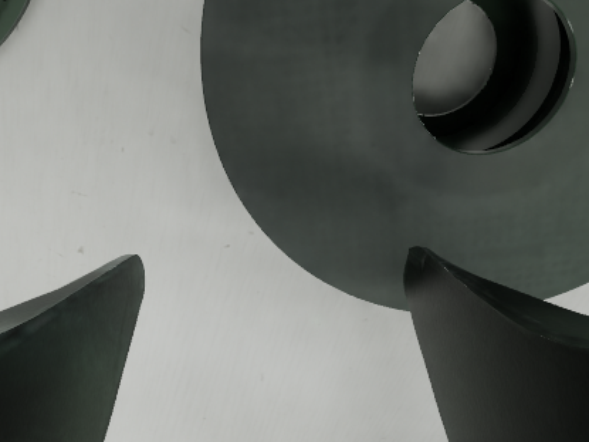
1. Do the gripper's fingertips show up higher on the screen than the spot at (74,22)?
No.
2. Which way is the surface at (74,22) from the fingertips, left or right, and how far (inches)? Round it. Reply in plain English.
The left/right gap between the gripper fingers and the surface at (74,22) measures 4 in to the left.
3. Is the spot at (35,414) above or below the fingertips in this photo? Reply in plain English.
In the photo, the spot at (35,414) is below the fingertips.
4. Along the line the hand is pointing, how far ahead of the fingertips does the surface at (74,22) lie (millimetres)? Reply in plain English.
The surface at (74,22) lies ahead of the gripper tips, along the gripper axis, by 120 mm.
